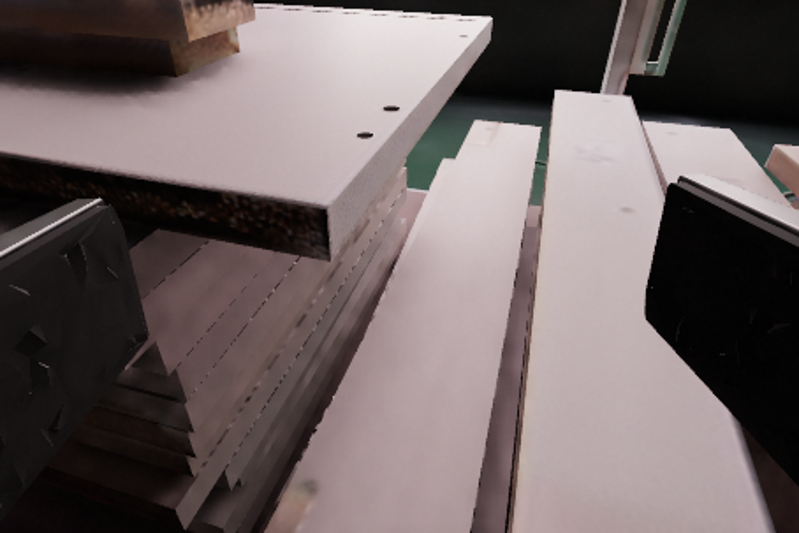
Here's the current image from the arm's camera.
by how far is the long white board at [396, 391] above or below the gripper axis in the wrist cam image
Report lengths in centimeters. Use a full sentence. The up/down move of the end effector in its own frame that lines it up with the long white board at [396, 391] is 14 cm down.
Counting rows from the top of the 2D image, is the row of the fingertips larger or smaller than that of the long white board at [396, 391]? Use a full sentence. The row number is smaller for the fingertips.
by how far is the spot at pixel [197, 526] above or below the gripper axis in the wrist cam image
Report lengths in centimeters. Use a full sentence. The up/down move of the end effector in its own frame that lines it up with the spot at pixel [197, 526] is 21 cm down.
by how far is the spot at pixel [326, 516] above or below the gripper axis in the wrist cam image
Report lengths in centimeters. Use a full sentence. The up/down move of the end effector in its own frame that lines it up with the spot at pixel [326, 516] is 15 cm down.
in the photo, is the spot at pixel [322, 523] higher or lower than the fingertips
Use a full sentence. In the photo, the spot at pixel [322, 523] appears lower than the fingertips.
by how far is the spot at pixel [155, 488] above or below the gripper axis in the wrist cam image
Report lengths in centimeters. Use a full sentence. The up/down move of the end effector in its own frame that lines it up with the spot at pixel [155, 488] is 15 cm down.
